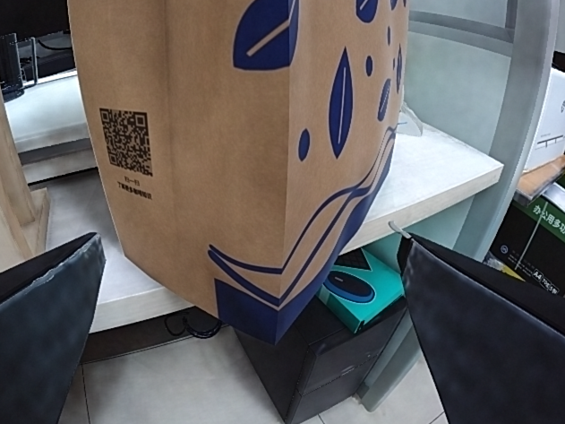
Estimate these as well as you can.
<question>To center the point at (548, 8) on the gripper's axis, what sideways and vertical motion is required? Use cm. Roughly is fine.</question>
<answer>right 33 centimeters and up 16 centimeters</answer>
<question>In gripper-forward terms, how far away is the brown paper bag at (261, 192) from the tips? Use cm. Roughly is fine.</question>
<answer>~2 centimeters</answer>
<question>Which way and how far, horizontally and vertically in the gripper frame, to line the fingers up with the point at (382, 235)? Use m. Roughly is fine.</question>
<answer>right 0.11 meters and down 0.08 meters</answer>
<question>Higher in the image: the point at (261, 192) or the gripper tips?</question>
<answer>the point at (261, 192)</answer>
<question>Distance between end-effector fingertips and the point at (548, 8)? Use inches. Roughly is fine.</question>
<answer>~16 inches</answer>
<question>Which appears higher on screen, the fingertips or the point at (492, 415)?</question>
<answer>the fingertips</answer>
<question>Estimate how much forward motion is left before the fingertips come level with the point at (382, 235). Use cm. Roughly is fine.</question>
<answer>~14 centimeters</answer>
